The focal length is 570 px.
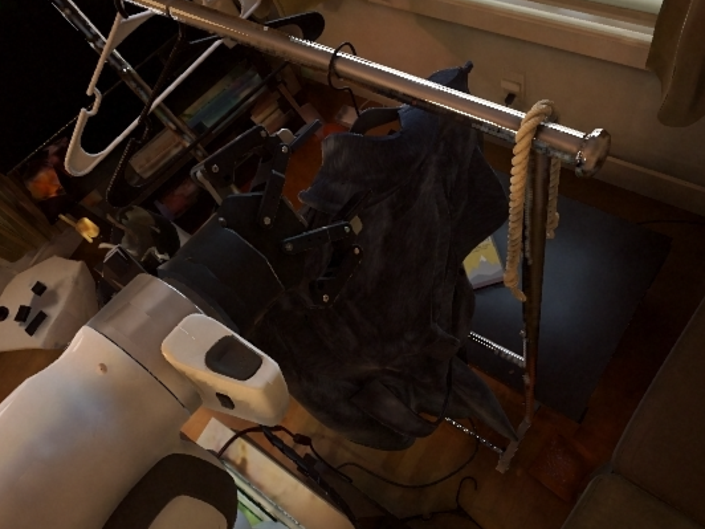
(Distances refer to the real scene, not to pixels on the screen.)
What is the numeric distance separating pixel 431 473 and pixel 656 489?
0.735 m

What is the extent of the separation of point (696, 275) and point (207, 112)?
6.098 ft

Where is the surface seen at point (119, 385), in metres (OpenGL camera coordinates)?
(-0.129, -0.067, -0.315)

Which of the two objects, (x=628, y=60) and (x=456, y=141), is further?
(x=628, y=60)

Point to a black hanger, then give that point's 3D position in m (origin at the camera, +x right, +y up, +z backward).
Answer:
(125, 198), at (-0.311, 0.091, -0.774)

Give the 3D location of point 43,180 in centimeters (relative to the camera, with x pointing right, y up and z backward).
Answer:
(-109.0, 29.4, -198.5)

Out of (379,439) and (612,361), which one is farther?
(612,361)

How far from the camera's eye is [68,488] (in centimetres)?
29.4

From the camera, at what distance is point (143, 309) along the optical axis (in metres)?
0.334

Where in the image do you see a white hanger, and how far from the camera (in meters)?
[122, 25], 0.741 meters

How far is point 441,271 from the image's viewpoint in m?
0.837

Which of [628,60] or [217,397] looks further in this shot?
[628,60]

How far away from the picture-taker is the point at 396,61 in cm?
222.7

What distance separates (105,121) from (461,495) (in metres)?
1.847

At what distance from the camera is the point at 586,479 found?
5.790 feet

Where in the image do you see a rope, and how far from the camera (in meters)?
(526,129), 0.389 meters

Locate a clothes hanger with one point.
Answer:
(366,117)

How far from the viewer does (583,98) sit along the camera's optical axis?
6.000 ft

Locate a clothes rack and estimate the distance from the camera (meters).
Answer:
(589, 155), 0.377 meters

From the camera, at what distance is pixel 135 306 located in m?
0.336

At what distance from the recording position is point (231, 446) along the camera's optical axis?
1.351 m

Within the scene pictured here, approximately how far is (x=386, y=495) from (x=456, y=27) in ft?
5.119
